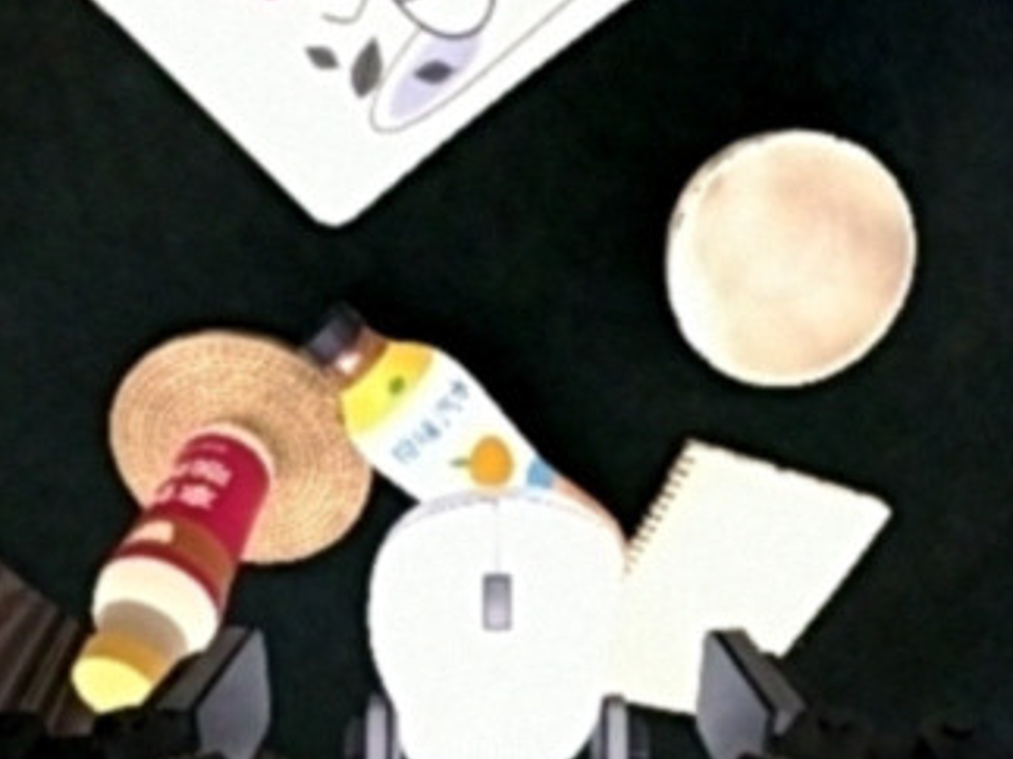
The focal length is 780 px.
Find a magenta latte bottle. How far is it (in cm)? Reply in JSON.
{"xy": [183, 603], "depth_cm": 30.6}
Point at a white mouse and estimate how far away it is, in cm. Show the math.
Position in the image: (531, 685)
Edges: (370, 636), (611, 636)
Apparent size = 611 - 370 = 241 px
True size ≈ 5.8 cm
Depth = focal length * true size / apparent size = 780 * 5.8 / 241 = 18.8 cm
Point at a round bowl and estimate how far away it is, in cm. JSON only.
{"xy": [763, 233], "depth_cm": 34.7}
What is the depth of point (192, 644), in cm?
31.0
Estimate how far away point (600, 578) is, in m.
0.170
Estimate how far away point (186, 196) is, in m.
0.356
